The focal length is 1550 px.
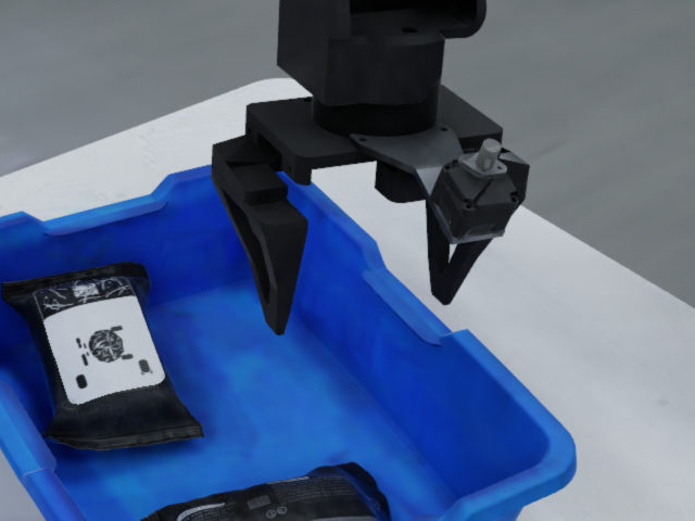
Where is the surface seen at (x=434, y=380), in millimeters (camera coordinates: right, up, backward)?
(47, -64, -825)

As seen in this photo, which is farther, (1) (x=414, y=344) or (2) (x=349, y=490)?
(1) (x=414, y=344)

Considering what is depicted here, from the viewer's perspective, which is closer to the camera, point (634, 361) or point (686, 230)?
point (634, 361)

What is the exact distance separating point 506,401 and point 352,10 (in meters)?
0.229

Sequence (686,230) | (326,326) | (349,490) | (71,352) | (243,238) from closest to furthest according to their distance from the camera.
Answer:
(243,238) < (349,490) < (71,352) < (326,326) < (686,230)

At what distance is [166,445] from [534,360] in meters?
0.227

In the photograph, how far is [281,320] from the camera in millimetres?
711

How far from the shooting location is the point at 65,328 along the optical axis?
84.7 cm

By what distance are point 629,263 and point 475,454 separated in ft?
5.201

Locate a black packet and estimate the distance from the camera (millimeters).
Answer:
(121, 369), 829 millimeters

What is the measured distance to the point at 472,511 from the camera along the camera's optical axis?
69.9 centimetres

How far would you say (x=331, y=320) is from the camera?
0.902 meters

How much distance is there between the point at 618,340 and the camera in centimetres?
93.8

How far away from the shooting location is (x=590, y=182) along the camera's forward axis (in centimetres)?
252.0

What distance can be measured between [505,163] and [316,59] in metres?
0.106

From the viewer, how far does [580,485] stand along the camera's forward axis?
83.2 cm

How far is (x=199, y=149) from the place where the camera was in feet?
3.585

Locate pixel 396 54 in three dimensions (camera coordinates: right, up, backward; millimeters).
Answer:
(21, 86, -647)
